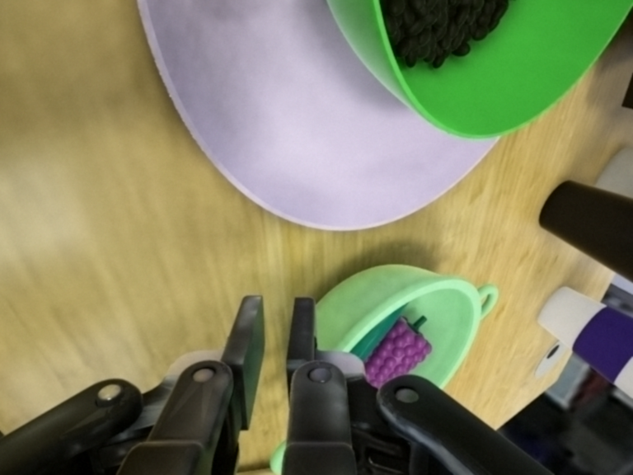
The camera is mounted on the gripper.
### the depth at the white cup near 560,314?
529 mm

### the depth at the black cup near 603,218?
350 mm

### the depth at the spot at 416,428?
76 mm

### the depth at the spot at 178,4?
138 mm

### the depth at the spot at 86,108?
145 mm

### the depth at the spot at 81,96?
143 mm

